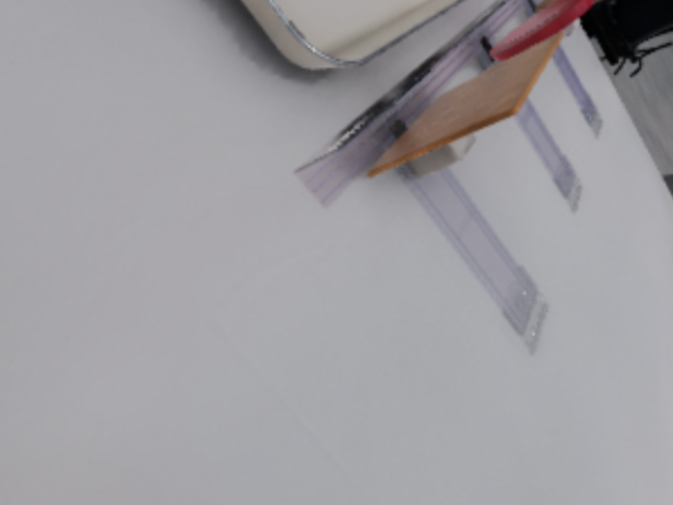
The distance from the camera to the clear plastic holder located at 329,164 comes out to 8 in.
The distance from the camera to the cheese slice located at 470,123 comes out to 6 in.
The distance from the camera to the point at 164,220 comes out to 7 in.
